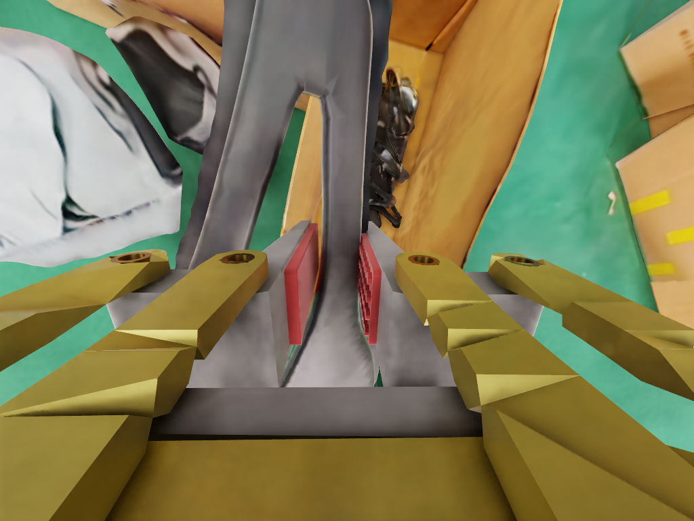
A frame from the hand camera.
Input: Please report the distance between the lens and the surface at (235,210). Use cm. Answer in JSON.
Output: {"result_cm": 7.4}
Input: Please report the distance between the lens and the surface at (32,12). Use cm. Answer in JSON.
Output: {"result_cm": 78.0}
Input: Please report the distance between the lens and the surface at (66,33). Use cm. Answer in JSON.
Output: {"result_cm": 79.4}
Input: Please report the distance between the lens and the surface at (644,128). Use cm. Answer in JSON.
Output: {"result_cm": 88.8}
